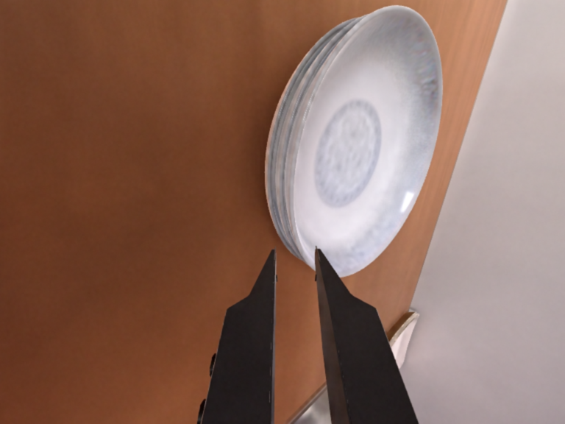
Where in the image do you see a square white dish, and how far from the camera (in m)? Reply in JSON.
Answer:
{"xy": [402, 336], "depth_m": 0.695}

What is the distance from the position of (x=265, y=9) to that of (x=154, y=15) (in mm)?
72

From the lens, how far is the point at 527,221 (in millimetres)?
456

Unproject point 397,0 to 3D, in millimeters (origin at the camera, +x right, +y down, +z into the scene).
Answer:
(114, -209, 232)

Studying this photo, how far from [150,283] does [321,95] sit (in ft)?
0.575

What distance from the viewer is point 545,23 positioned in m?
0.385

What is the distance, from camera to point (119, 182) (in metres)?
0.134

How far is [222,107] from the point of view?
6.18 inches

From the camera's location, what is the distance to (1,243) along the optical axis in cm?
11.1

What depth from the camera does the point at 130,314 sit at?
163mm

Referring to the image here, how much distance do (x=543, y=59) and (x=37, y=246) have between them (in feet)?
2.245

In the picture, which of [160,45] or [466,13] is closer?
[160,45]

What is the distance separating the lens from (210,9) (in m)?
0.135

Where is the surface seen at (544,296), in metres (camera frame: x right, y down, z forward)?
(0.516, 0.166, 0.462)

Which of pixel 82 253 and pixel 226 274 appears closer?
pixel 82 253

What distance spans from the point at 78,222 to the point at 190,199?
0.060 meters

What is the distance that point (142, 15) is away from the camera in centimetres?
11.7

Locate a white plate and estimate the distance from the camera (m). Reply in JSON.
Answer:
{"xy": [355, 145], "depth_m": 0.212}

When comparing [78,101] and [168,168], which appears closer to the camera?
[78,101]
